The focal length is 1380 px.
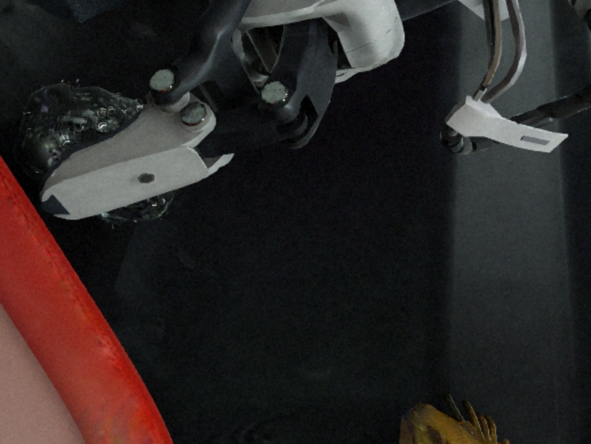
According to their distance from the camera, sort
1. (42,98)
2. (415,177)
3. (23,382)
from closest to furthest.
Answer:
1. (23,382)
2. (42,98)
3. (415,177)

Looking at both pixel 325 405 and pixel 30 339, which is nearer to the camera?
pixel 30 339

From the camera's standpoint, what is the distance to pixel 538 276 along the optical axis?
547 mm

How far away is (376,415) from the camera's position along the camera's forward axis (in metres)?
0.45

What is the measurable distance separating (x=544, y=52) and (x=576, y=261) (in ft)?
0.54

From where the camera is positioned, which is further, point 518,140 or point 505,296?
point 505,296

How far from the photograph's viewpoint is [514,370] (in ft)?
1.60

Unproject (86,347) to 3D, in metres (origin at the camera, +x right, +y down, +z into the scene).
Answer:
(-0.043, 0.026, 0.287)

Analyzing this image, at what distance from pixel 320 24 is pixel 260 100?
2.9 centimetres

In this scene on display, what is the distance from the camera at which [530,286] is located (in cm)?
53.6

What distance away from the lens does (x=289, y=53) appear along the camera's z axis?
1.281 ft

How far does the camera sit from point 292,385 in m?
0.48

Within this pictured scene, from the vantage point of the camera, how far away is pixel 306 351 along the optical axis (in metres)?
0.49

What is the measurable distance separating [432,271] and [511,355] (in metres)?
0.04

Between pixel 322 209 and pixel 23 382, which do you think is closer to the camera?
pixel 23 382

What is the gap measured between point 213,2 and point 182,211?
0.657 ft

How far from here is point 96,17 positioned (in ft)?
2.05

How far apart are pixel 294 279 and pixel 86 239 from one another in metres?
0.08

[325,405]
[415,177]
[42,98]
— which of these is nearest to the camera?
[325,405]

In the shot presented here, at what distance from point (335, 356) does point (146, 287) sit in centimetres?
9.2

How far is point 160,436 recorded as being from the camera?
0.918ft

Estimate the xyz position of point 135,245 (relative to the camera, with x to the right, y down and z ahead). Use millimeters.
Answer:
(-63, 9, 547)

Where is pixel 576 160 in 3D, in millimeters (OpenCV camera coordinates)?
(130, -28, 636)
